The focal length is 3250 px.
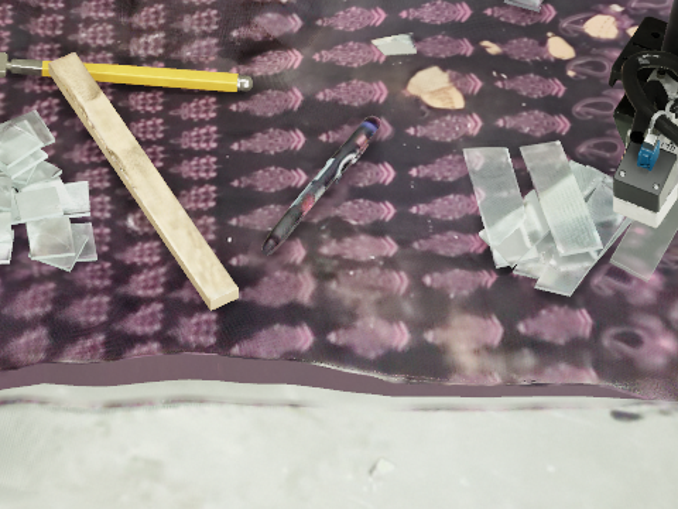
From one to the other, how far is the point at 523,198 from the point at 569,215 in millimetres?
35

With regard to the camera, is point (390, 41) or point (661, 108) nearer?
point (661, 108)

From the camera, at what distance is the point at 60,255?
77.43 inches

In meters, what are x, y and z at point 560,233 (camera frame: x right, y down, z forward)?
(0.136, -0.013, 1.996)

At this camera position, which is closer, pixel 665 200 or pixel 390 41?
pixel 665 200

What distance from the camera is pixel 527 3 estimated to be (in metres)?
2.135

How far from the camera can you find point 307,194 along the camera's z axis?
200.4 centimetres

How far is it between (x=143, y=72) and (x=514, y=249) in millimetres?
268

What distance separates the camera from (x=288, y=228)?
1.987 meters

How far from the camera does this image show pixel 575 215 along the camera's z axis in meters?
2.007

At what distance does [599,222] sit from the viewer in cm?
201.3

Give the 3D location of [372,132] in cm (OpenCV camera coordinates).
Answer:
(2.1, -7.7, 205.3)

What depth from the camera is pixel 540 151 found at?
2052 mm

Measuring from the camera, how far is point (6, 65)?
6.788 feet

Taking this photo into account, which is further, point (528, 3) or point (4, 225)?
point (528, 3)

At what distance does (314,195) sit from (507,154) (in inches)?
5.29

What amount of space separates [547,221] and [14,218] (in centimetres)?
32.7

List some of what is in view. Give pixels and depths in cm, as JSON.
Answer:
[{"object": "marker pen", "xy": [348, 151], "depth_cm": 203.5}, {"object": "clear glass strip", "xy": [564, 225], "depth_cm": 200.1}, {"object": "wooden straightedge", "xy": [137, 177], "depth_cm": 200.3}, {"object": "yellow glass cutter", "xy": [134, 75], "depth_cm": 206.5}, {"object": "glass square", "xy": [40, 232], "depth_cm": 197.6}]
